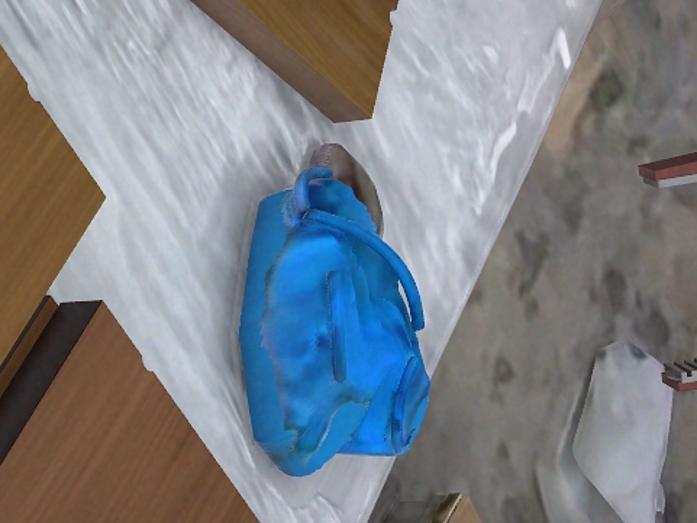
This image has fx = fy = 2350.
Hey, which is nearer the camera, pixel (326,49) or pixel (105,397)?

Pixel (105,397)

Tell me the distance from the viewpoint to pixel (244,338). I need it in meters.

1.104 m

Need depth of pixel (261,21) from the camera. I need it in meters.

1.098 m

